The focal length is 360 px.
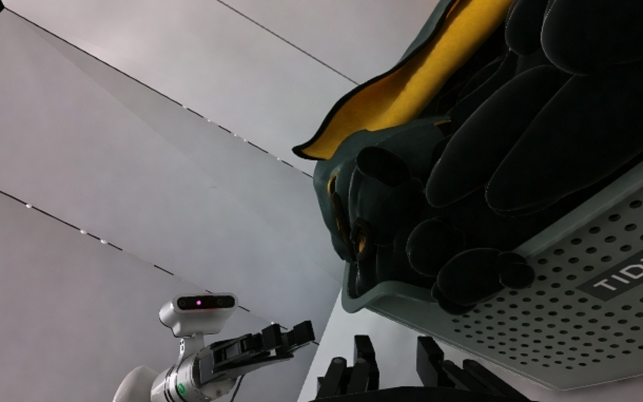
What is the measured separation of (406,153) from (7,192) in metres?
0.962

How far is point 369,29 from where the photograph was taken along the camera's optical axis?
0.578 m

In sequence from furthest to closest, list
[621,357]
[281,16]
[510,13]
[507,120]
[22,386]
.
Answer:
1. [22,386]
2. [281,16]
3. [621,357]
4. [510,13]
5. [507,120]

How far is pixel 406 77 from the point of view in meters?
0.325

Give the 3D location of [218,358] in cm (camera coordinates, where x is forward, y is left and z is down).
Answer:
(33.4, 9.4, 14.4)

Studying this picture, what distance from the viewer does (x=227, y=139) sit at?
3.286 ft

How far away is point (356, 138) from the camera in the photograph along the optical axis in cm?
30.7

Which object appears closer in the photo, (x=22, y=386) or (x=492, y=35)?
(x=492, y=35)

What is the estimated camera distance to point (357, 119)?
0.327 meters

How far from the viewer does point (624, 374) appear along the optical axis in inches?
10.33

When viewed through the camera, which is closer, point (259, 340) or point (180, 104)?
point (259, 340)

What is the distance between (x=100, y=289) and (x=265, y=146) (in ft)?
1.721

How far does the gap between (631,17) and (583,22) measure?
1.5 centimetres

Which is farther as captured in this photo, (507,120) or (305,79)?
(305,79)

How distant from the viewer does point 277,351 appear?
0.376m

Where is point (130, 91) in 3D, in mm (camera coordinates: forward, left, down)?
(954, 506, -290)

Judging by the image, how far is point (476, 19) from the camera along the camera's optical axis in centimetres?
23.5

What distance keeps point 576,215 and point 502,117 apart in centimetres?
5.9

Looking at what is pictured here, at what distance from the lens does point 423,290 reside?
0.811ft

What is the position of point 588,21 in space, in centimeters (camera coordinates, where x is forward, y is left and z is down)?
(13.7, -10.0, -6.7)

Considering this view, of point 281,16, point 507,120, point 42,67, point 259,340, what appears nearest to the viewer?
point 507,120

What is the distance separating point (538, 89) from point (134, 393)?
566mm

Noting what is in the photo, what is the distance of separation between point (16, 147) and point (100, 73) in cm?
26.8
